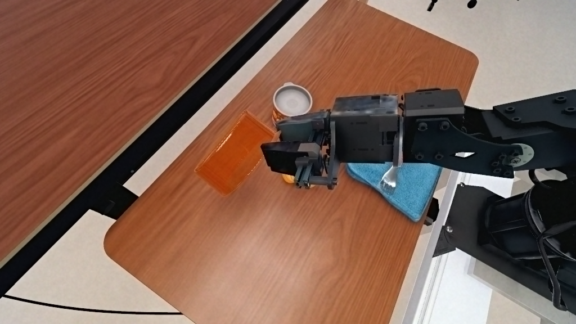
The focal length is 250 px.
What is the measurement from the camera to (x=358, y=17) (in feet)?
1.98

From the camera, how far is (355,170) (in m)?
0.40

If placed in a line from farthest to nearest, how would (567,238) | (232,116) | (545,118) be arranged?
(232,116) → (567,238) → (545,118)

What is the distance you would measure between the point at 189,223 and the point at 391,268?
0.30 m

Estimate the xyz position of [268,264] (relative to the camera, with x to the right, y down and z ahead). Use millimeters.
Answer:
(-27, 143, 349)

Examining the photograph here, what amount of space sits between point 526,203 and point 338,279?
26.2 cm

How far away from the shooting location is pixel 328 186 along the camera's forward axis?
175 millimetres

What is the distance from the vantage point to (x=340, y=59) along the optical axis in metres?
0.54

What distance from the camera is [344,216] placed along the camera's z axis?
0.39 meters

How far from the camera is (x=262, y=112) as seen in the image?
0.46m

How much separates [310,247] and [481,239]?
0.26 metres

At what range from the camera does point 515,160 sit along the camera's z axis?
0.15 m

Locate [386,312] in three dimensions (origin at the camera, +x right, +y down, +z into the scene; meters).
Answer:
(0.132, 0.203, 0.336)

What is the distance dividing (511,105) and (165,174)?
412 mm

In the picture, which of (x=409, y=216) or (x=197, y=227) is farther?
(x=409, y=216)

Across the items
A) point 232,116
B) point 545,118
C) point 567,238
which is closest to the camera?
point 545,118

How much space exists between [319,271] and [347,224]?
82 mm

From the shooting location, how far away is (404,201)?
0.40m

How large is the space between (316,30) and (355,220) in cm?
43.1

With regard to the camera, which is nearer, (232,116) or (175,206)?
(175,206)

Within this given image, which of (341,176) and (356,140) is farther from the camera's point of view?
(341,176)

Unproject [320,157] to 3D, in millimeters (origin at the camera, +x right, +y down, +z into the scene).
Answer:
(25, -3, 194)

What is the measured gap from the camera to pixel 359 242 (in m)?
0.37
